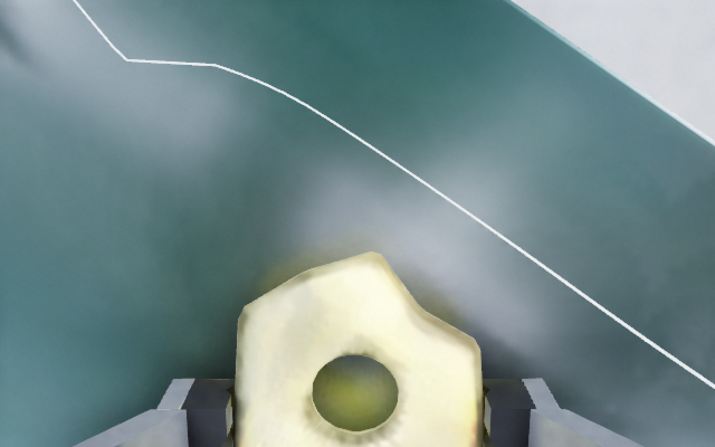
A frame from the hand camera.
Query: In this image, is pixel (251,139) over 30 cm away from the camera?
Result: no
Query: How far is the yellow sponge at (320,331) from me, looking through this camera?
Result: approximately 15.6 cm
Query: What's the depth of pixel (191,160) in this frame?
Result: approximately 17.5 cm
Query: What is the true 3D distance from pixel (371,59) to pixel (141,121)?
Result: approximately 5.8 cm
Query: What's the z-distance of pixel (690,420) from the camera?
Result: approximately 17.9 cm
